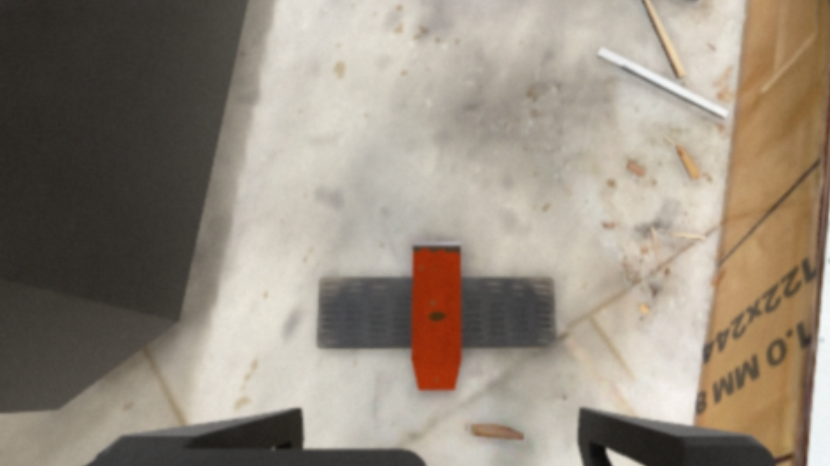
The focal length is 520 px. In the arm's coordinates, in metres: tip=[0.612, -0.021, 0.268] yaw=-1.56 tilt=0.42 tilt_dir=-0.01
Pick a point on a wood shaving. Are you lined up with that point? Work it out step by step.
Wood shaving: pixel (489, 431)
Spot straight below the gripper: (442, 407)
Gap right in the image ≈ 0.032 m
Gap up in the image ≈ -0.016 m
Image right, in the arm's axes = (cos(yaw), sin(yaw)) = (cos(-1.56), sin(-1.56)) = (0.011, -1.000)
Image up, in the arm's axes = (-sin(yaw), cos(yaw)) = (1.000, 0.011)
Move = gap right × image right + gap up × image up = 0.032 × (0.011, -1.000) + (-0.016) × (1.000, 0.011) = (-0.016, -0.032) m
Goal = tip + move = (0.612, -0.021) + (-0.016, -0.032) = (0.596, -0.053) m
Distance to move = √((-0.016)² + (-0.032)²) = 0.036 m
Lined up (within 0.02 m)? 0.036 ≥ 0.02, so no
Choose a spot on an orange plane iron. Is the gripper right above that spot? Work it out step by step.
Orange plane iron: pixel (440, 335)
Spot straight below the gripper: (442, 407)
Gap right in the image ≈ -0.001 m
Gap up in the image ≈ 0.049 m
Image right, in the arm's axes = (cos(yaw), sin(yaw)) = (cos(-1.56), sin(-1.56)) = (0.011, -1.000)
Image up, in the arm's axes = (-sin(yaw), cos(yaw)) = (1.000, 0.011)
Move = gap right × image right + gap up × image up = -0.001 × (0.011, -1.000) + 0.049 × (1.000, 0.011) = (0.049, 0.002) m
Goal = tip + move = (0.612, -0.021) + (0.049, 0.002) = (0.661, -0.019) m
Distance to move = √(0.049² + 0.002²) = 0.049 m
Lined up (within 0.02 m)? 0.049 ≥ 0.02, so no
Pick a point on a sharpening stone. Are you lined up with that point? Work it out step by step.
Sharpening stone: pixel (520, 319)
Spot straight below the gripper: (442, 407)
Gap right in the image ≈ 0.055 m
Gap up in the image ≈ 0.059 m
Image right, in the arm's axes = (cos(yaw), sin(yaw)) = (cos(-1.56), sin(-1.56)) = (0.011, -1.000)
Image up, in the arm's axes = (-sin(yaw), cos(yaw)) = (1.000, 0.011)
Move = gap right × image right + gap up × image up = 0.055 × (0.011, -1.000) + 0.059 × (1.000, 0.011) = (0.060, -0.054) m
Goal = tip + move = (0.612, -0.021) + (0.060, -0.054) = (0.672, -0.075) m
Distance to move = √(0.060² + (-0.054)²) = 0.081 m
Lined up (within 0.02 m)? 0.081 ≥ 0.02, so no
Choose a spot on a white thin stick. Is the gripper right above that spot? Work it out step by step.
White thin stick: pixel (722, 112)
Spot straight below the gripper: (442, 407)
Gap right in the image ≈ 0.213 m
Gap up in the image ≈ 0.219 m
Image right, in the arm's axes = (cos(yaw), sin(yaw)) = (cos(-1.56), sin(-1.56)) = (0.011, -1.000)
Image up, in the arm's axes = (-sin(yaw), cos(yaw)) = (1.000, 0.011)
Move = gap right × image right + gap up × image up = 0.213 × (0.011, -1.000) + 0.219 × (1.000, 0.011) = (0.221, -0.211) m
Goal = tip + move = (0.612, -0.021) + (0.221, -0.211) = (0.833, -0.232) m
Distance to move = √(0.221² + (-0.211)²) = 0.306 m
Lined up (within 0.02 m)? 0.306 ≥ 0.02, so no
